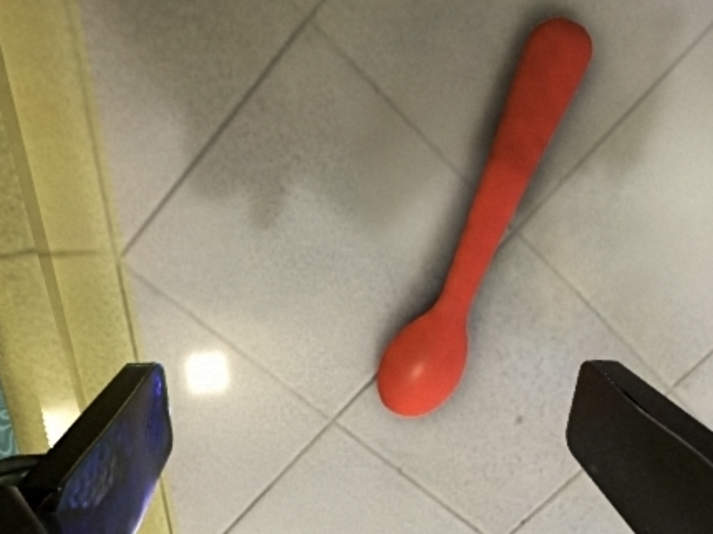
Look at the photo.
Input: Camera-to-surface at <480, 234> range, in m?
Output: 0.173 metres
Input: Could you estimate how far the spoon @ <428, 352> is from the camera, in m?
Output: 0.177 metres
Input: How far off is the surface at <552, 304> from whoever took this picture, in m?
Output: 0.193 metres
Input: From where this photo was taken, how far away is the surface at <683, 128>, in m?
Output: 0.187 metres
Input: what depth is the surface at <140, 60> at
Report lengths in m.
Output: 0.155 metres
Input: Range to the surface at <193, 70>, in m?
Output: 0.158 metres
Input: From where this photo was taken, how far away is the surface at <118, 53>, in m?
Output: 0.154 metres
